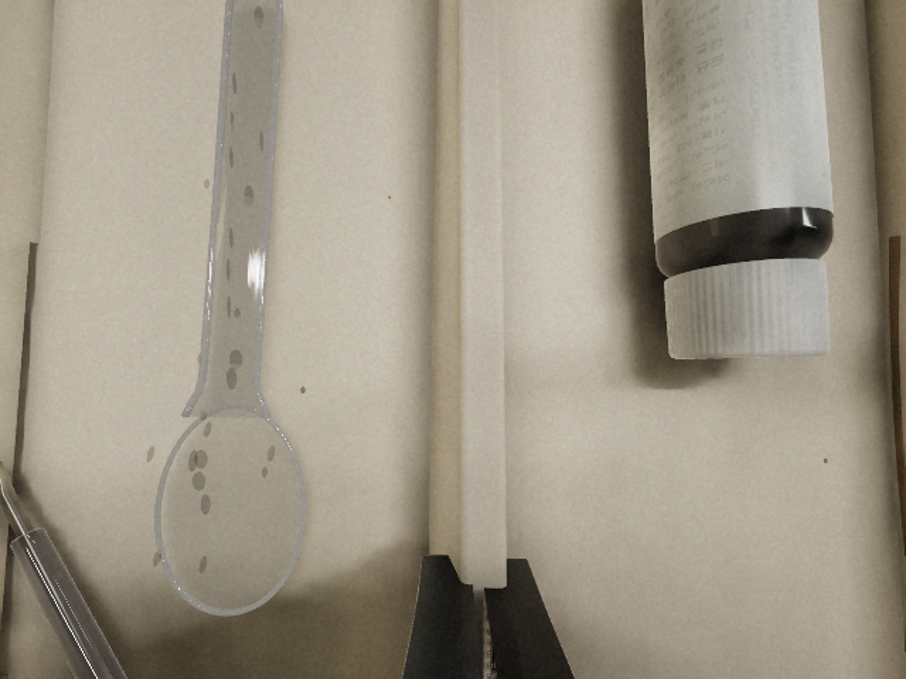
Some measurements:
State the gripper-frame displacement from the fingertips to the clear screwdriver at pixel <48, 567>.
left: 73 millimetres, then up: 4 millimetres, then forward: 7 millimetres

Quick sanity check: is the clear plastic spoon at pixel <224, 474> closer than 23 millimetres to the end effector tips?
no

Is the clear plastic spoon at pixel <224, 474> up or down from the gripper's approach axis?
up

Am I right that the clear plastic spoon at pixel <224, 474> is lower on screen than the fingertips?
no

